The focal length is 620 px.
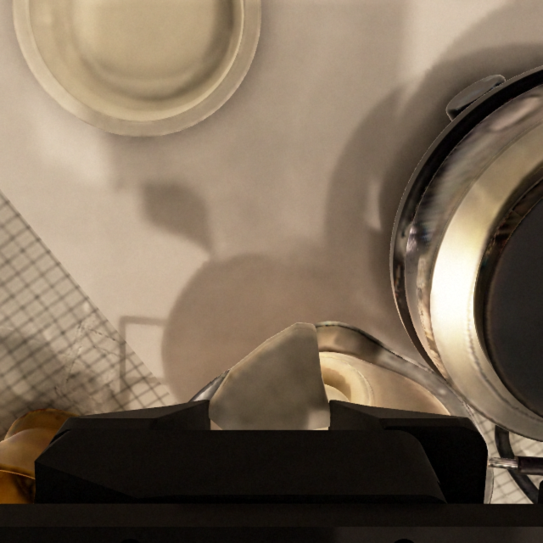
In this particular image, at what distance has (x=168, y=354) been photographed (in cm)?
28.1

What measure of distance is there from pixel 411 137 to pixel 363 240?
0.152ft

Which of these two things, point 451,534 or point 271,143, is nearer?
point 451,534

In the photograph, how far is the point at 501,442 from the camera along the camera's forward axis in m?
0.279

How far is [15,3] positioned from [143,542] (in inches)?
6.92

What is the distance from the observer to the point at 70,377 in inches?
11.24

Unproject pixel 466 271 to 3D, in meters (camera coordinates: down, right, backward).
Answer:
(0.000, 0.062, -0.196)

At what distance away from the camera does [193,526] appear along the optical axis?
0.090 meters

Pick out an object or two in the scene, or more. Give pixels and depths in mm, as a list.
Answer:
- off-white wedge (267, 394): 186 mm

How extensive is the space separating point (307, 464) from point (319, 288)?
0.165 meters

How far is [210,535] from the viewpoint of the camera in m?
0.090

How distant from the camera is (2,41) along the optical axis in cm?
23.3

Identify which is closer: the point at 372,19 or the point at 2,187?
the point at 372,19

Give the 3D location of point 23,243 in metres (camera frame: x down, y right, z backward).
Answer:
(-0.012, -0.105, -0.262)

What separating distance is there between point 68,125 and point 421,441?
0.621ft

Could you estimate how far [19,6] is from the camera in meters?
0.197

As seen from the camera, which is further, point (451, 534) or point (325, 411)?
point (325, 411)

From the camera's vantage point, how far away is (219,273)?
0.267 m
